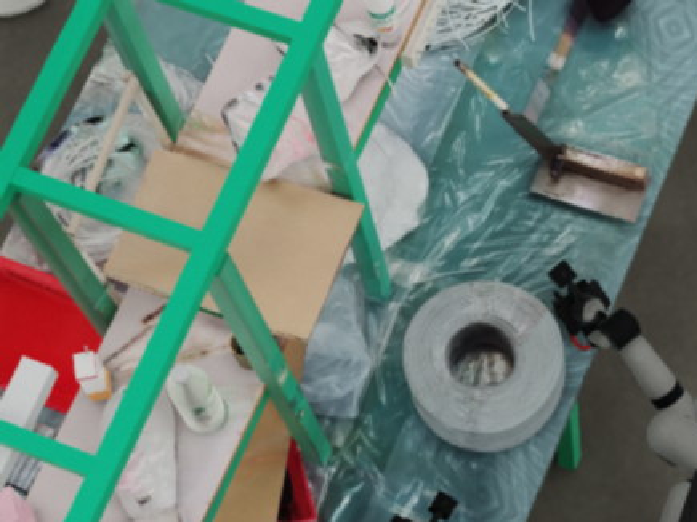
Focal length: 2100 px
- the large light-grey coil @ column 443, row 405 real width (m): 0.31
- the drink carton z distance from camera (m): 3.56
